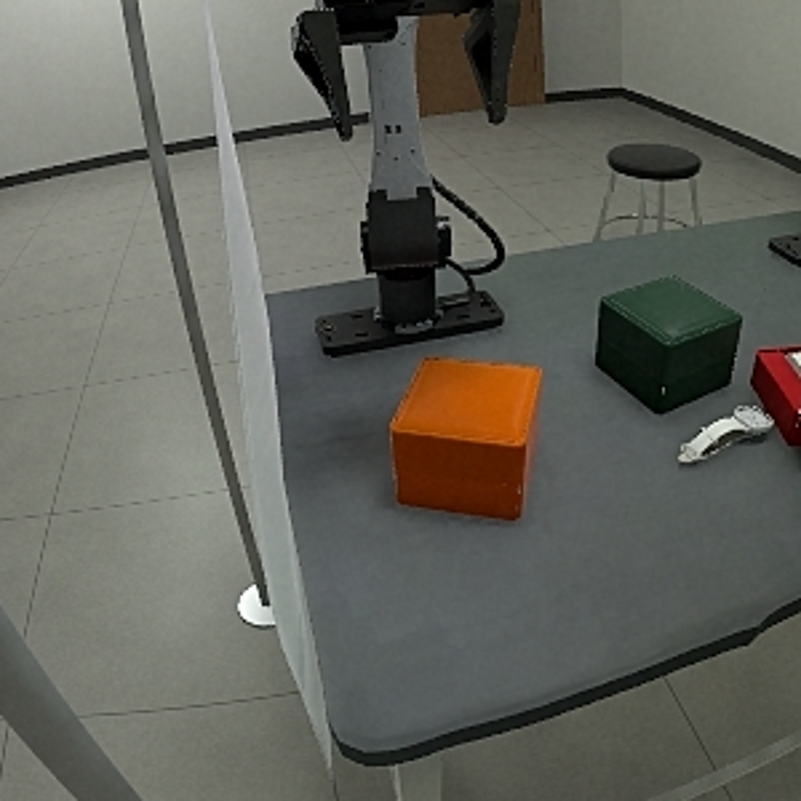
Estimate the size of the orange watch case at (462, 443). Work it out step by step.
Real size ≈ 12.0 cm
Edges: (456, 512), (471, 360)
Size in pixels = √((471 − 456)² + (512 − 360)²) = 153 px
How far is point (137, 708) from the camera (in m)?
1.117
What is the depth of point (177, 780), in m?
0.982
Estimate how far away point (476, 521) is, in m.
0.505
